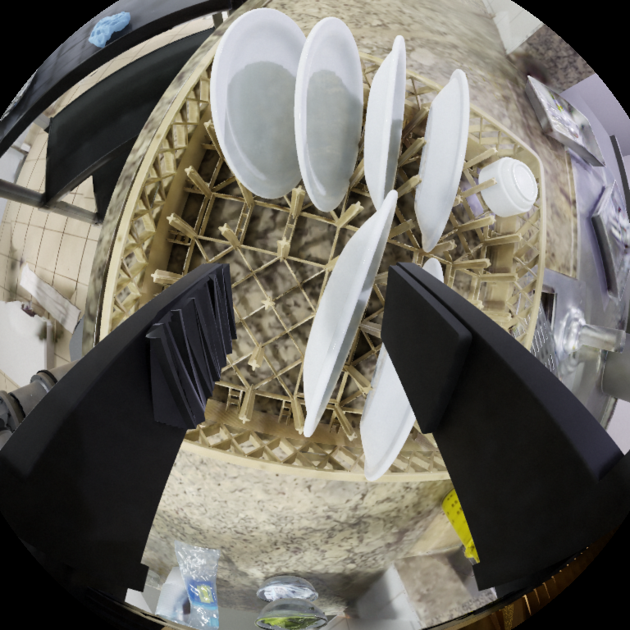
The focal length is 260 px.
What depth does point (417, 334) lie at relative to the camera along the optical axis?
5.7cm

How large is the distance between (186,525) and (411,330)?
0.552 meters

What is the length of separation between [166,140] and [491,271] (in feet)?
1.583

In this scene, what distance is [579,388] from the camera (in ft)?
1.337

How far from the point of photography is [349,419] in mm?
340

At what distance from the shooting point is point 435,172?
0.161 meters

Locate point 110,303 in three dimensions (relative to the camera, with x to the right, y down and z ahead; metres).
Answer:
(-0.196, -0.011, 0.190)

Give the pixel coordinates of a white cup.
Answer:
[508,175]

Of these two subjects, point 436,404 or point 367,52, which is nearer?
point 436,404

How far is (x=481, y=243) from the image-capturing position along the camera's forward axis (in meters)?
0.328

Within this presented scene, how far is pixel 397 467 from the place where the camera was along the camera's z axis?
253mm

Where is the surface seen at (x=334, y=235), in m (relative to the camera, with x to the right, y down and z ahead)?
(0.025, -0.101, 0.315)

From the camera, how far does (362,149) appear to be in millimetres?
282

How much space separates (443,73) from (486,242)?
0.387 m

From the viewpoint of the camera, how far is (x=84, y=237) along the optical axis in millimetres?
974

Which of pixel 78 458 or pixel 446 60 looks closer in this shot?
pixel 78 458

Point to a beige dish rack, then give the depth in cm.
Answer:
(169,199), 24.5 cm

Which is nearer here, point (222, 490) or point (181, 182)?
point (181, 182)

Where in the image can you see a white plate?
(327,322)

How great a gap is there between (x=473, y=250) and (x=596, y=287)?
54.5 cm
